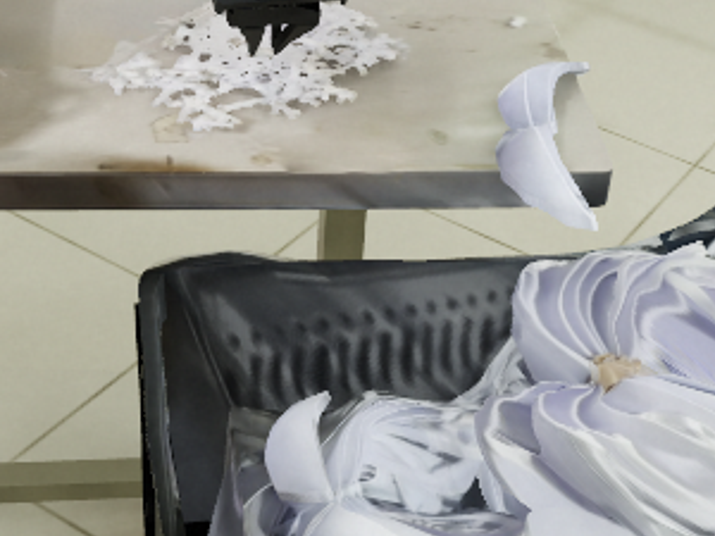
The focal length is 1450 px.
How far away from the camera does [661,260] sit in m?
1.111

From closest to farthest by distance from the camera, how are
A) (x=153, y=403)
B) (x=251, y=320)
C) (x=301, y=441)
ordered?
1. (x=153, y=403)
2. (x=301, y=441)
3. (x=251, y=320)

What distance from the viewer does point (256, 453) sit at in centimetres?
118.5

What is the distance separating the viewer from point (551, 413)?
102.4 cm

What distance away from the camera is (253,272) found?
1.142 meters

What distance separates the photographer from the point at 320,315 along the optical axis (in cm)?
117.9

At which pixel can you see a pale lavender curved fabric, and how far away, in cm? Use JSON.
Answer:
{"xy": [525, 148], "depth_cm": 107.1}

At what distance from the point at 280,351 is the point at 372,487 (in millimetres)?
150

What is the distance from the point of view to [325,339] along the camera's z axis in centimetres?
119.6

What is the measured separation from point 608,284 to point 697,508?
0.209m

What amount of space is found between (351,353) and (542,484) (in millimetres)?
234

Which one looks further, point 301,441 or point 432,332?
point 432,332

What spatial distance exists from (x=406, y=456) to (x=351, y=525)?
0.131 meters

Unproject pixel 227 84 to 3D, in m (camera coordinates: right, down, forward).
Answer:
(-0.104, -0.148, 1.177)

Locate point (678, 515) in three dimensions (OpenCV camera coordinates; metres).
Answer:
(0.224, 0.174, 1.008)

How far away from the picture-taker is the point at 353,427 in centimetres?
114.8

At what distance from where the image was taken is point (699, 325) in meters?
1.108

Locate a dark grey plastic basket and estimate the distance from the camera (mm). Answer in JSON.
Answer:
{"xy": [187, 368], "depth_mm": 1193}

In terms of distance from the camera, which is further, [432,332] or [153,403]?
[432,332]
